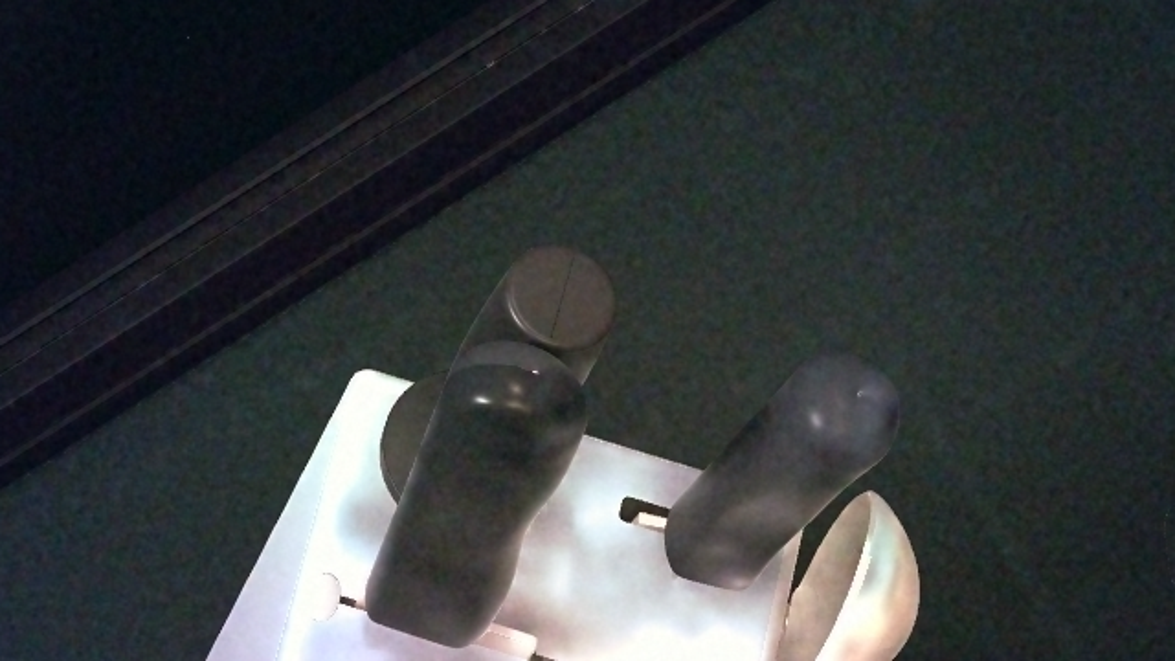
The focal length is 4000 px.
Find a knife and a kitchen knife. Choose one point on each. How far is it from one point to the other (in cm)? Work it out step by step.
Knife: pixel (801, 426), depth ≈ 49.0 cm
Kitchen knife: pixel (448, 597), depth ≈ 50.5 cm
Offset in the image plane ≈ 4.9 cm
Depth offset = 50.5 - 49.0 = 1.5 cm
Total distance = √(offset in the image plane² + depth offset²) = √(4.9² + 1.5²) = 5.1 cm
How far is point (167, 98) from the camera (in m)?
0.697
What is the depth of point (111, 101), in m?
0.691
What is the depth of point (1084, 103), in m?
0.687
